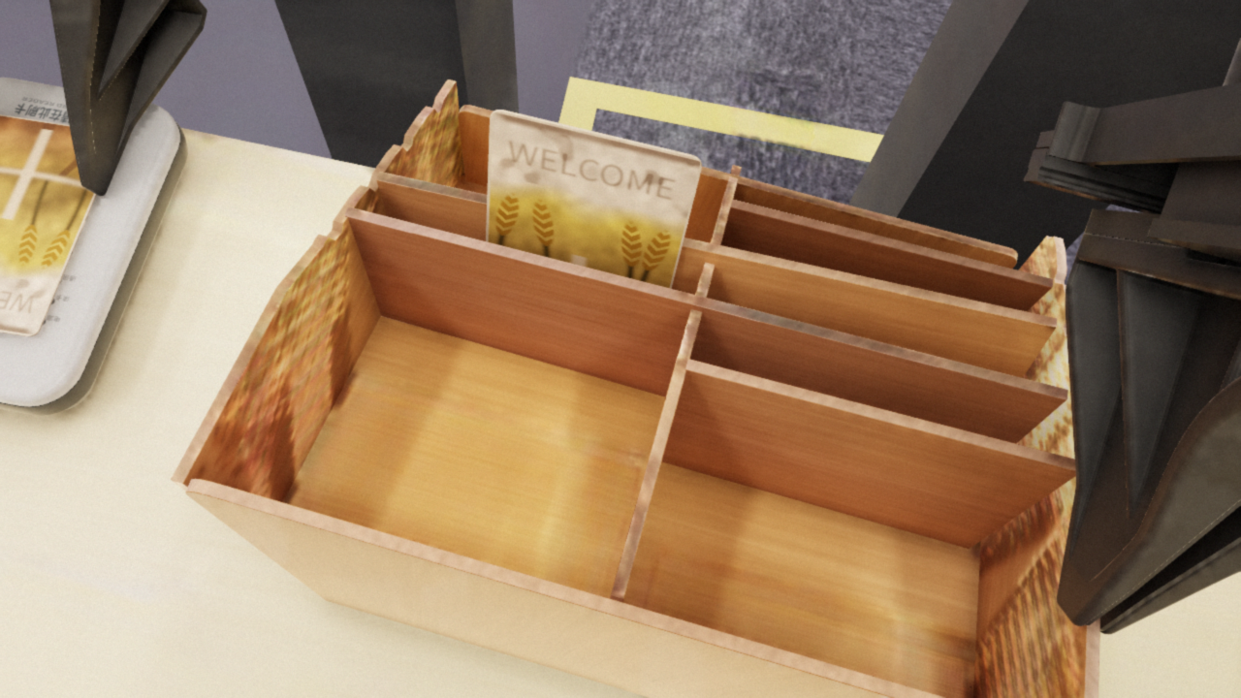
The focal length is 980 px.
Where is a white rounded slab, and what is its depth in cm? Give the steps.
Location: (83, 334)
Edge pixels: (24, 413), (153, 103)
Span in the image = √((153 − 24)² + (413 − 103)²) = 336 px
Physical span ≈ 12.7 cm
Depth = focal length × physical span / span in the image = 980 × 12.7 / 336 = 37.0 cm
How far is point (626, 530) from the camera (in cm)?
27.4
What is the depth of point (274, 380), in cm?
23.8
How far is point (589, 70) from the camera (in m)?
1.364
